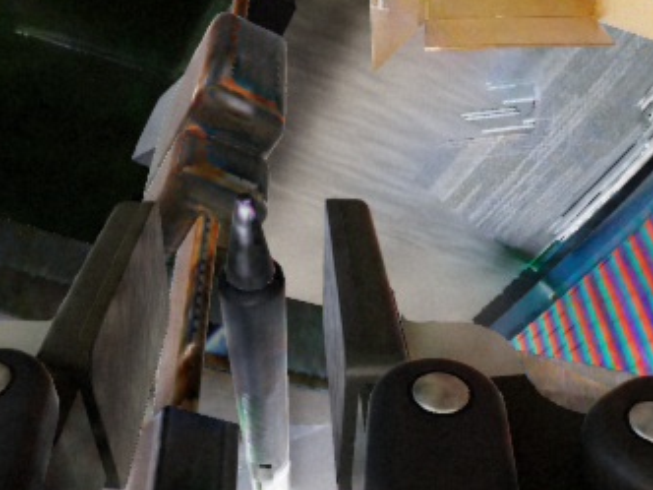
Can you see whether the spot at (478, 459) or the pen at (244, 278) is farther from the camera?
the pen at (244, 278)

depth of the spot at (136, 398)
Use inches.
around 3.0 inches

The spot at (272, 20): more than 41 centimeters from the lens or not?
yep

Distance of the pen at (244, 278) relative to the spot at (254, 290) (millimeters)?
around 3 millimeters

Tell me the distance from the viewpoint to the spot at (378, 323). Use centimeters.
around 6.3 centimeters

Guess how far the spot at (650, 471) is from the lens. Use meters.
around 0.042 meters

